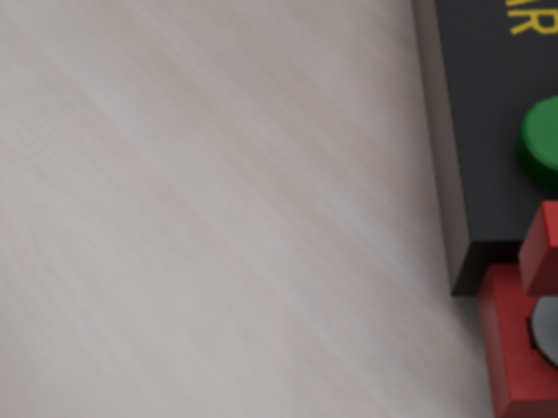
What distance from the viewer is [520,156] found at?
0.322 meters

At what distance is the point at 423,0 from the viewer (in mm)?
370

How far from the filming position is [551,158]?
31.4cm

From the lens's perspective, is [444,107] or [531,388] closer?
[531,388]

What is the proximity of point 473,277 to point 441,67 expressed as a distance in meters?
0.060

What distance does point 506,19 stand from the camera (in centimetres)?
34.9

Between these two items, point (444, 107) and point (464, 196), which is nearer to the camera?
point (464, 196)

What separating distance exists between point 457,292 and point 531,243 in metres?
0.064

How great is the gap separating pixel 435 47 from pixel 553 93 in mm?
36

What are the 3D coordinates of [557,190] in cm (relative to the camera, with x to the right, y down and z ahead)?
(7.1, -0.5, 32.1)

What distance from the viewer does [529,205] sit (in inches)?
12.53

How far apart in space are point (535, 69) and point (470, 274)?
60mm

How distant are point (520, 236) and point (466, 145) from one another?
1.16 inches

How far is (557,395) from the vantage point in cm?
30.5

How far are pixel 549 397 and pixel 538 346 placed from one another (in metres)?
0.013

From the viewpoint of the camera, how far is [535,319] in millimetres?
312

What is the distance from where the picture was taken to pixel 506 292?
12.55 inches

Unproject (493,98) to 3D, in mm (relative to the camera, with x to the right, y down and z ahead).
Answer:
(58, -30, 335)

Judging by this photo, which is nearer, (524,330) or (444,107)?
(524,330)

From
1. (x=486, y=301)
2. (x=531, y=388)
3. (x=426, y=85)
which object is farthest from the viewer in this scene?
(x=426, y=85)

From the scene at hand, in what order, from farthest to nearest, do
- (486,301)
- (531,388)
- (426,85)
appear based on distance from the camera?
1. (426,85)
2. (486,301)
3. (531,388)

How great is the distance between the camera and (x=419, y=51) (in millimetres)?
378

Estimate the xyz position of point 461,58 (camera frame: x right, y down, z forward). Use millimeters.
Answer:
(50, -41, 341)
